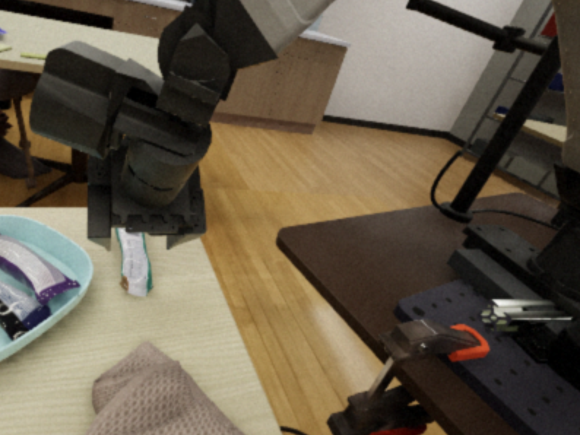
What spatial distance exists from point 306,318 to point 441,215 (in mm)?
961

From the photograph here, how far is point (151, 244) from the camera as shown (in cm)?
47.3

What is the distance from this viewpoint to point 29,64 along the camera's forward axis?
3.198 ft

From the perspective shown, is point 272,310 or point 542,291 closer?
point 542,291

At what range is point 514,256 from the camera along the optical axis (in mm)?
456

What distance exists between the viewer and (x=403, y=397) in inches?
14.20

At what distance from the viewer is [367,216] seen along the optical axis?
1.815ft

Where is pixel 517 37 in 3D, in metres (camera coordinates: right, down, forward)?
(0.301, -0.248, 0.555)

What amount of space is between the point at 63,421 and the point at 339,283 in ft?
0.921

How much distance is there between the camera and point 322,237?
468 mm

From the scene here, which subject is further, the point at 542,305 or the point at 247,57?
the point at 542,305

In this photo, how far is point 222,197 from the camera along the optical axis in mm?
2071

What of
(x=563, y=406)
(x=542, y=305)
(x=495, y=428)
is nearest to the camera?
(x=495, y=428)

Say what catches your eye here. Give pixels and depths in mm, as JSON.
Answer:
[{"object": "snack bar", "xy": [138, 273], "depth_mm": 400}, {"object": "purple protein bar", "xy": [27, 275], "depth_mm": 325}]

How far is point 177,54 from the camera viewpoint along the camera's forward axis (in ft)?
0.655

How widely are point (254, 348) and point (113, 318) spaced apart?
0.980 m

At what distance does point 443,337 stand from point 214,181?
2009mm

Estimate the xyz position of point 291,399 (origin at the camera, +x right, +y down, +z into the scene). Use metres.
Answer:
(-0.009, 0.561, 1.169)
